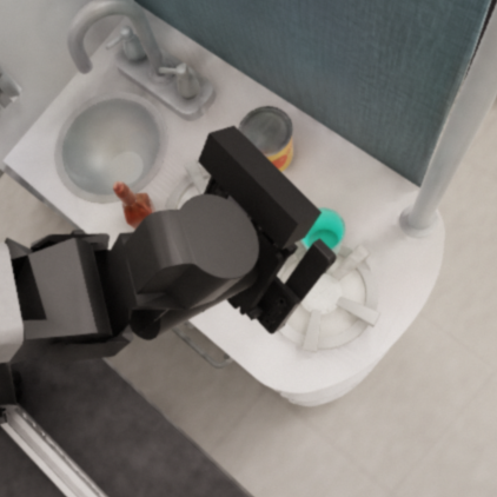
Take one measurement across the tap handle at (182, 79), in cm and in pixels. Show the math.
Real size ≈ 4.7 cm
Edge pixels: (172, 68), (197, 95)
Size in pixels = √((197 − 172)² + (95 − 68)²) = 37 px
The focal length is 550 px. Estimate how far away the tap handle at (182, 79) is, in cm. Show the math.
Depth = focal length × real size ÷ size in pixels = 550 × 4.7 ÷ 37 = 69.9 cm
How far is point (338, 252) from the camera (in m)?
0.639
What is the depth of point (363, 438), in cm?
106.8
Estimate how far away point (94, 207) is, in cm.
72.9
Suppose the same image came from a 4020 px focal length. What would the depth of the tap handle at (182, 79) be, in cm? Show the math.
Depth = focal length × real size ÷ size in pixels = 4020 × 4.7 ÷ 37 = 510.6 cm
